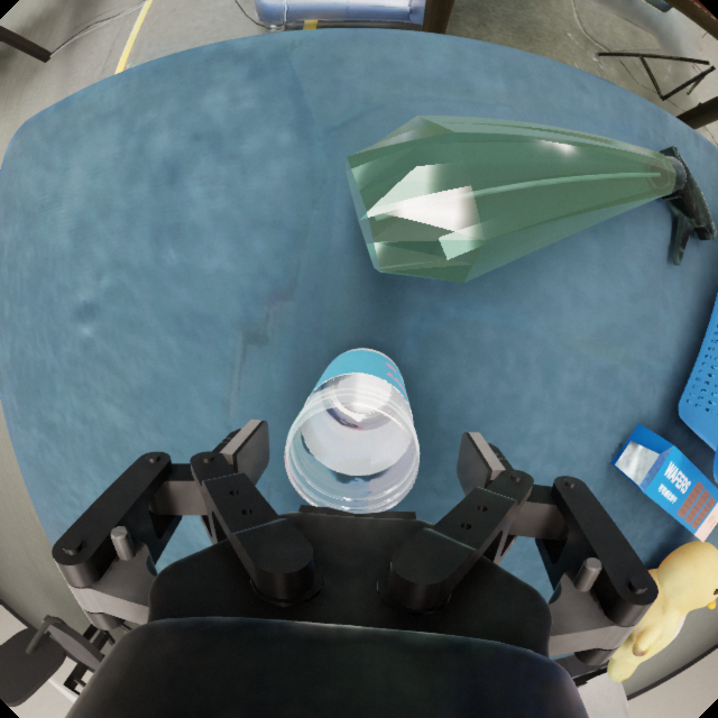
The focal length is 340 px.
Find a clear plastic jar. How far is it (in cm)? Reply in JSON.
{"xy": [355, 449], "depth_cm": 19.7}
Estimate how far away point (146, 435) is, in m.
0.25
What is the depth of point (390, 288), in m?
0.22
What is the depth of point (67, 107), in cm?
18.9
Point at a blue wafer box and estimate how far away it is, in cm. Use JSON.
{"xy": [661, 468], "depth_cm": 18.0}
